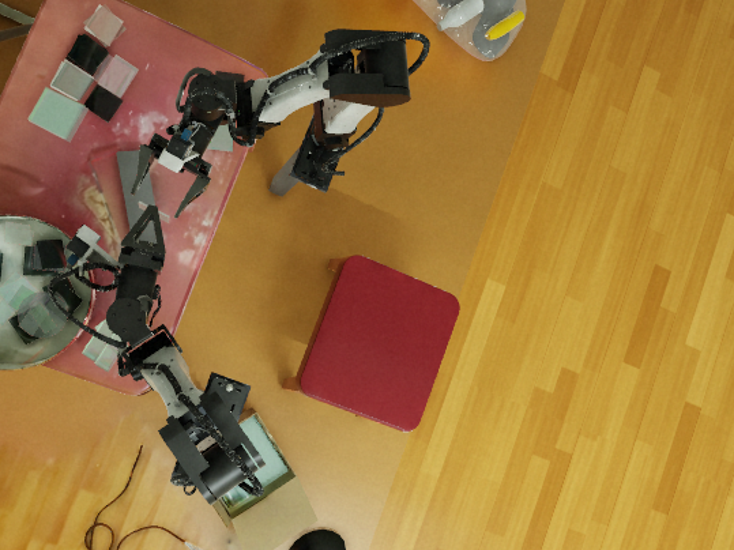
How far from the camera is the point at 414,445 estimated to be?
1.994 m

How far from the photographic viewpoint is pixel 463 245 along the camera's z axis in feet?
6.804

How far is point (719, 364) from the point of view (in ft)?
7.632

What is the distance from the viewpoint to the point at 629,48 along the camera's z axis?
7.493 ft

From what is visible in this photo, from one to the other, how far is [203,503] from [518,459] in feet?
3.082

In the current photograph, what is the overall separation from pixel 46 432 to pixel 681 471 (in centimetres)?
192.6

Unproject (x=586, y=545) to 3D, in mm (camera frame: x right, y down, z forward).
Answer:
(676, 837, 2144)

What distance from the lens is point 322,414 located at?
191.6 centimetres

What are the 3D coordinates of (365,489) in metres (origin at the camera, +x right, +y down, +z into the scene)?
(-0.005, 0.611, 1.942)

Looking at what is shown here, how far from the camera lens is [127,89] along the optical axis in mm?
1270

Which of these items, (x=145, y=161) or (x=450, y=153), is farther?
(x=450, y=153)

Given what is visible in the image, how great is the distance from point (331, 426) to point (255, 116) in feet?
3.551

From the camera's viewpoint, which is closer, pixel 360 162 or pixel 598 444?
pixel 360 162

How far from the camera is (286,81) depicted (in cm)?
102.0

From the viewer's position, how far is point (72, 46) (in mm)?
1233

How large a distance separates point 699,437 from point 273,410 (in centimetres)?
140.7

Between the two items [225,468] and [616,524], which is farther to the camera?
[616,524]
